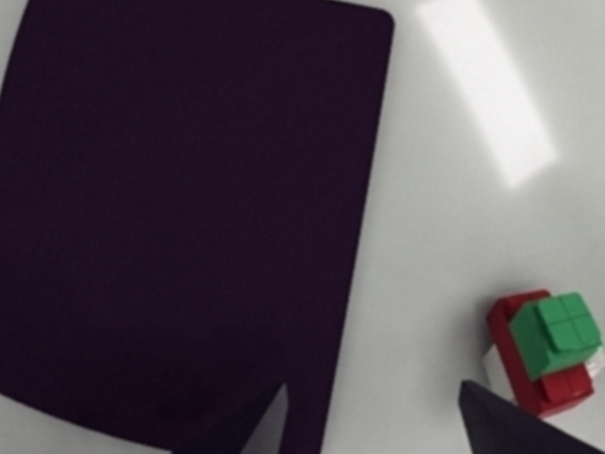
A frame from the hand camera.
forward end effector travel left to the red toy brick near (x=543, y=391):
3 cm
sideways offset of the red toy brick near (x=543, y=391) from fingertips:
Right by 8 cm
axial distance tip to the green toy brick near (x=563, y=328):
4 cm
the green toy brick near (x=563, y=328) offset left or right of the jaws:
Right by 8 cm
